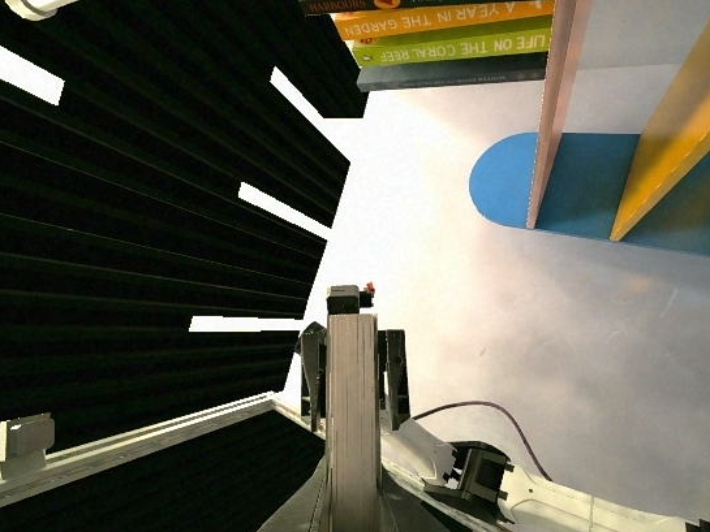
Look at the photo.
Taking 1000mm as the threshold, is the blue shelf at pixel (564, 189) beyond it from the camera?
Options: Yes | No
No
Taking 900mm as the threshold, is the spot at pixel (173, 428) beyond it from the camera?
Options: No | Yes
No
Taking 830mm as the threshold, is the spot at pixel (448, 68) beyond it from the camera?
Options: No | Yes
No
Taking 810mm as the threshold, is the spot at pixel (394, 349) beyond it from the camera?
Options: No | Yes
No
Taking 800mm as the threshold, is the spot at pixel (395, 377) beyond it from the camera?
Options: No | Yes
No
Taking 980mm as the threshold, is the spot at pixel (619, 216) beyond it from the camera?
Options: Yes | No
No
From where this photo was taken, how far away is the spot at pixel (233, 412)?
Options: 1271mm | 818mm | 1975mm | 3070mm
818mm
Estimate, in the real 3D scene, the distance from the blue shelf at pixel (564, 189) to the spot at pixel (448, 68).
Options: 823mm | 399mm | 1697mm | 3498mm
399mm
